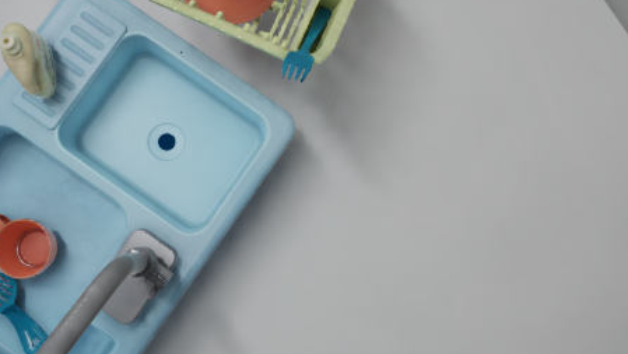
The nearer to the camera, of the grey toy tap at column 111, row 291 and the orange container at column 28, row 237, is the grey toy tap.
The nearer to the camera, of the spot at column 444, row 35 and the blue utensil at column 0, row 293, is the blue utensil at column 0, row 293.
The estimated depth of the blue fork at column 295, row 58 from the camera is 54.8cm.
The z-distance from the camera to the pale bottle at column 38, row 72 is 57.0cm.
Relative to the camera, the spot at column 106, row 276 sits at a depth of 46.5cm.
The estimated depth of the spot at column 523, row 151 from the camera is 76.6cm.
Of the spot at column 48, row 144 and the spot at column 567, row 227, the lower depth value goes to the spot at column 48, row 144.
